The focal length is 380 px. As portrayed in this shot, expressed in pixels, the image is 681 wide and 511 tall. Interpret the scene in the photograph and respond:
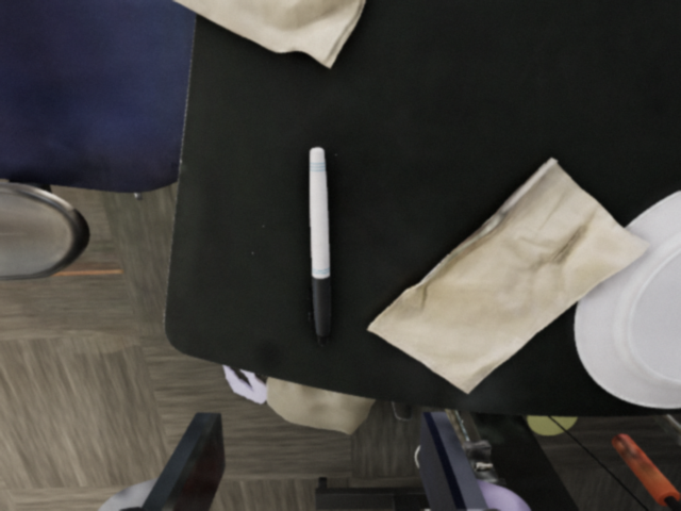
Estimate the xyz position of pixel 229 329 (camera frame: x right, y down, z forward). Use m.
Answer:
(-0.083, 0.055, 0.284)

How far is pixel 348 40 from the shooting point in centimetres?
21.6

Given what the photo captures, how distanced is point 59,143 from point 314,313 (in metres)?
0.421

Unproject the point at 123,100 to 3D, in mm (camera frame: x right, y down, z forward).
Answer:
(-256, -183, 447)

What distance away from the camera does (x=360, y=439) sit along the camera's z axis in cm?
126.6

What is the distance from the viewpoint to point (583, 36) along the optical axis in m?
0.216

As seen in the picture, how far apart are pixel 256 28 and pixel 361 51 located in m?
0.059

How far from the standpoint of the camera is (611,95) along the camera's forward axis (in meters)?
0.227

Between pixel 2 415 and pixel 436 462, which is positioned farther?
pixel 2 415

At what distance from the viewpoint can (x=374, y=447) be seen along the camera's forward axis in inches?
50.37

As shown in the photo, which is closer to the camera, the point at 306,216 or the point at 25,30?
the point at 306,216

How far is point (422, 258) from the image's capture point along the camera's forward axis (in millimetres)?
264

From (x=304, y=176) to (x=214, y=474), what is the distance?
175mm

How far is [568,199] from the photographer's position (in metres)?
0.247

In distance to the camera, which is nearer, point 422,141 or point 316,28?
point 316,28

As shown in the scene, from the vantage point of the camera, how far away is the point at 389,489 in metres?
1.264

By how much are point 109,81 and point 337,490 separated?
4.290 ft
